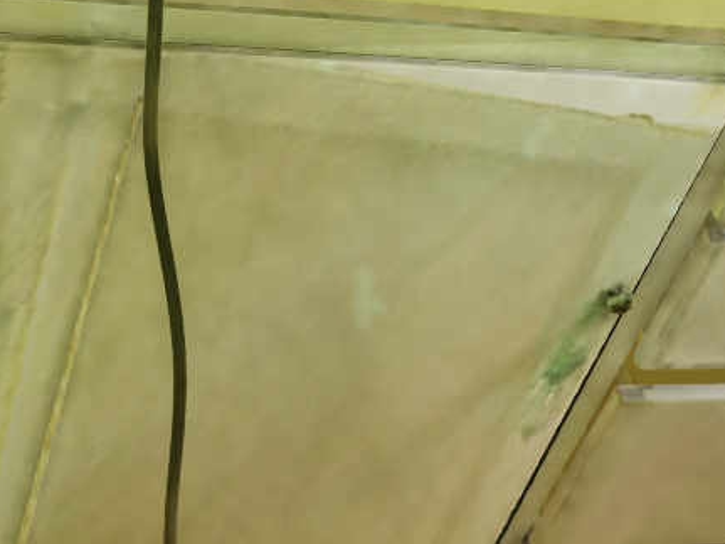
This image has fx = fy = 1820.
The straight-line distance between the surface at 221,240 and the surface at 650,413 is 395mm.
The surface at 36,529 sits 1326mm from the camera.
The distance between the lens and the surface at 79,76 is 1010mm.
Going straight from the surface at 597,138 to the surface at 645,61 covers 62mm.
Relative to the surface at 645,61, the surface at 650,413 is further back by 245mm.
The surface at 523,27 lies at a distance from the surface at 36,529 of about 532mm.
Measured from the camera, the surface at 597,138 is 1145mm away.
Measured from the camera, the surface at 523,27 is 1075mm away.
